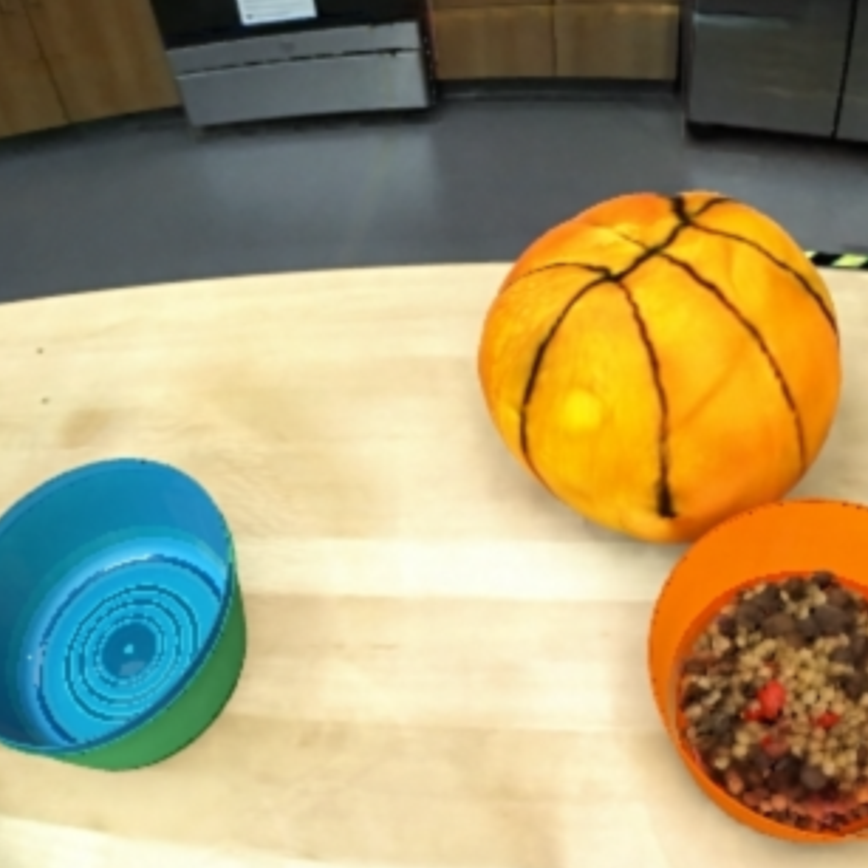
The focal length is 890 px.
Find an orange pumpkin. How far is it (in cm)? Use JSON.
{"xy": [634, 402], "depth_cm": 27.9}
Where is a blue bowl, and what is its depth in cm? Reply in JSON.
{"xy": [86, 581], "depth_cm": 34.4}
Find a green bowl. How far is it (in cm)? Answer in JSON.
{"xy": [134, 747], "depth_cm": 27.7}
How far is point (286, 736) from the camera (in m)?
0.313
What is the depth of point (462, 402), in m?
0.396
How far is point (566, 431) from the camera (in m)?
0.293
